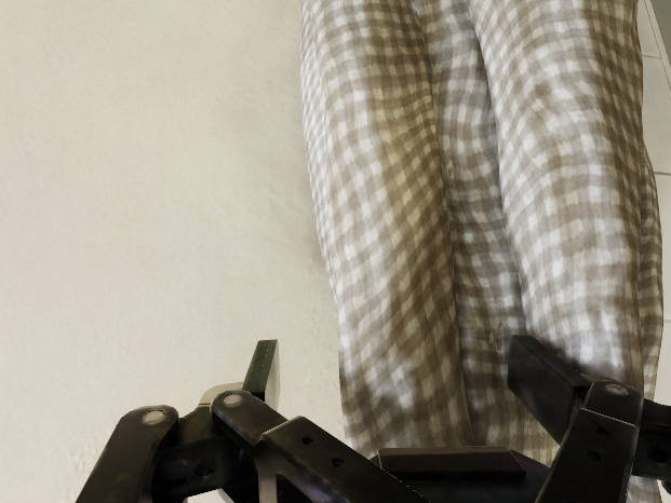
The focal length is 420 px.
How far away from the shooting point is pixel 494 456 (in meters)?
0.089

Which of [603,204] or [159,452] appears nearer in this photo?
[159,452]

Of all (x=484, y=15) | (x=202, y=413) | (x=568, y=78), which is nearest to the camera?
(x=202, y=413)

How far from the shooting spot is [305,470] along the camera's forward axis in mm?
77

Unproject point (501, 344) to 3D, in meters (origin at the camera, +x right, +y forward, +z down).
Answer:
(0.066, 0.166, 0.037)

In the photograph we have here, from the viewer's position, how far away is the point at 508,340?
16.6 centimetres

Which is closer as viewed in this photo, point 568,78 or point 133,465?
point 133,465

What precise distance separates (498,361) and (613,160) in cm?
8.4

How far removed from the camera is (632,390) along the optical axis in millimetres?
111

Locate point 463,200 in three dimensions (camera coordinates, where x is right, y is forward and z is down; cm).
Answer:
(5.4, 17.8, -2.2)

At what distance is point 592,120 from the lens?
153mm

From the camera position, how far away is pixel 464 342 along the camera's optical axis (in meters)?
0.158

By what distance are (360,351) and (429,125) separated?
0.096m

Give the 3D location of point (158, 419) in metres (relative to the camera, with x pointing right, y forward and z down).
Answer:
(-0.042, 0.099, 0.040)

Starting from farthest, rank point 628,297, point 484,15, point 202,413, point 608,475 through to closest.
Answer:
1. point 484,15
2. point 628,297
3. point 202,413
4. point 608,475

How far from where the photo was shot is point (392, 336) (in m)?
0.138

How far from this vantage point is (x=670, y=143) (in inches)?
12.60

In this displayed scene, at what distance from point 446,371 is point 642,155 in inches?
4.91

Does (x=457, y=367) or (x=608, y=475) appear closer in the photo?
(x=608, y=475)

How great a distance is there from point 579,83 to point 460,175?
0.172ft

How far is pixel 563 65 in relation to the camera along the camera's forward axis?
16.1 centimetres

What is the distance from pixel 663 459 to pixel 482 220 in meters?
0.097

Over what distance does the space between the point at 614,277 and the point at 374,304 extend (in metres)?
0.078
